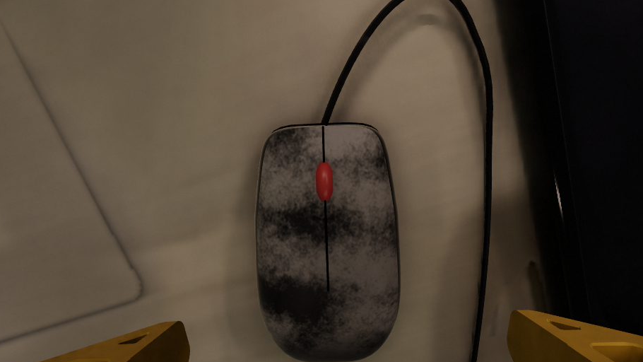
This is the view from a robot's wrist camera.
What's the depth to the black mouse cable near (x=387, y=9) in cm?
10.6
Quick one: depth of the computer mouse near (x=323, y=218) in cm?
10.2
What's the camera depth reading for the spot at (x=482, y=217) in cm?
13.3
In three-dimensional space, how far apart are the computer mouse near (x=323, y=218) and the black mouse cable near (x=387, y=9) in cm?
8.0
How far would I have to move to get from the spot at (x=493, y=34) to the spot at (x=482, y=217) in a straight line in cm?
7.9
